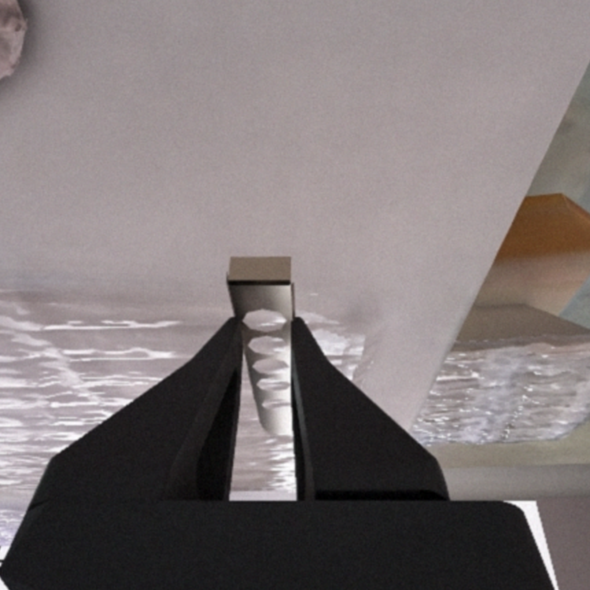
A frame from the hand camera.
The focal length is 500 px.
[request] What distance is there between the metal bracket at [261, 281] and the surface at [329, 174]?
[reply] ~80 mm
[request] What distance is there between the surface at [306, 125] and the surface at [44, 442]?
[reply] ~407 mm
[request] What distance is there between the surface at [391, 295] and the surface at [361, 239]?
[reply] ~50 mm
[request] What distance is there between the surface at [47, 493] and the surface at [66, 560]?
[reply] ~10 mm
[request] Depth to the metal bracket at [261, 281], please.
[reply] ~125 mm
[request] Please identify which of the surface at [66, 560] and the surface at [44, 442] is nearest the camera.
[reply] the surface at [66, 560]
